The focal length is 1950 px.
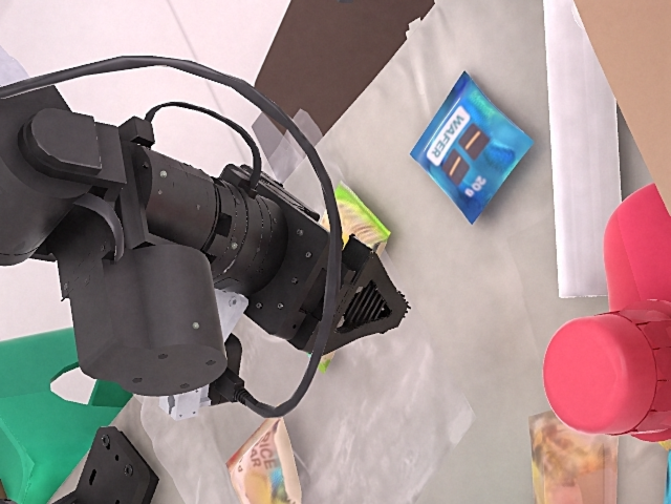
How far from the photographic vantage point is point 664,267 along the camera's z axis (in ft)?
2.78

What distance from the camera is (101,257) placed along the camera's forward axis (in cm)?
97.2

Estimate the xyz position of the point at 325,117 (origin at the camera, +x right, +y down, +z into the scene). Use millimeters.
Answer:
(-9, -120, 1736)

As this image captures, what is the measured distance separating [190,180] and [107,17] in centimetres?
155.1

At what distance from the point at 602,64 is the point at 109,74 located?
1.85 m

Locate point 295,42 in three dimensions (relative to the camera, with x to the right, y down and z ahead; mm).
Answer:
(-37, -190, 1768)

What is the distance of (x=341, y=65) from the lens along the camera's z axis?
171.9 cm

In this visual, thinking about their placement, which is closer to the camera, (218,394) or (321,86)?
(218,394)

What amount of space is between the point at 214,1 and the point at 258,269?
1.33 metres

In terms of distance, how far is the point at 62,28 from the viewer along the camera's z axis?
2.62 m

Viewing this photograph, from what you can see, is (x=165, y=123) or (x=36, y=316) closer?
(x=165, y=123)

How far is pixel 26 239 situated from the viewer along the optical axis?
0.98m

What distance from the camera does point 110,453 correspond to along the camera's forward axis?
1.55 meters

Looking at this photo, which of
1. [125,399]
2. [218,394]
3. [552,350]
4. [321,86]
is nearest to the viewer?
[552,350]

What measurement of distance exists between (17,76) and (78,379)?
1642mm

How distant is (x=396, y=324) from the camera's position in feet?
3.72

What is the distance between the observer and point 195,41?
93.89 inches
